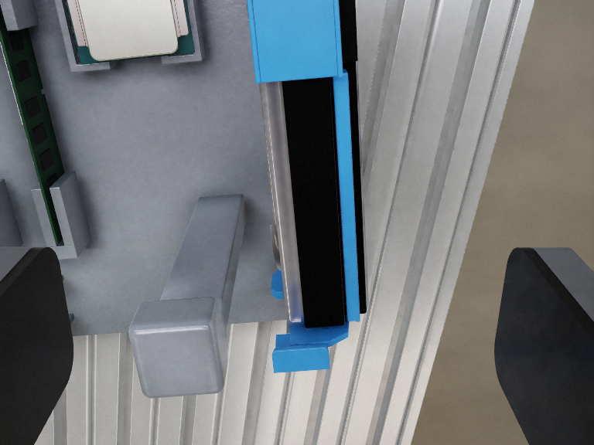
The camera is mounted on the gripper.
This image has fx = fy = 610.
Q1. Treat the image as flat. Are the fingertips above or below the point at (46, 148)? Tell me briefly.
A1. In the image, the fingertips are below the point at (46, 148).

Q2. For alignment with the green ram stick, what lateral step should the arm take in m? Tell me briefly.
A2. Around 0.119 metres to the left.

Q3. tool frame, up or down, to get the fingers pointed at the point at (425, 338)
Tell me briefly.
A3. Shift down.

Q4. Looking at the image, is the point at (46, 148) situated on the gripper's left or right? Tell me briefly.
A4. I'd say left.

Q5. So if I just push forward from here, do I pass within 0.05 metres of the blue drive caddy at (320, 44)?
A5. Yep.

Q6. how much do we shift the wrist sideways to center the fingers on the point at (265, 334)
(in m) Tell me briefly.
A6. Maybe 0.017 metres to the left.

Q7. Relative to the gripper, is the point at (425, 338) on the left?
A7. Nope.

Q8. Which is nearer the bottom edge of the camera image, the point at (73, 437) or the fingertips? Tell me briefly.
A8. The point at (73, 437) is closer to the bottom edge than the fingertips.

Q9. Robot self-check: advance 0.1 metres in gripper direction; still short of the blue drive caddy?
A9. Nope.

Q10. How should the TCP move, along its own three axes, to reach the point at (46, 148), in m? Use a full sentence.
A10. Move the gripper 0.120 metres to the left, 0.041 metres down and 0.212 metres forward.

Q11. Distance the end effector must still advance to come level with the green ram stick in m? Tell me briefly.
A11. That'd be 0.210 metres.

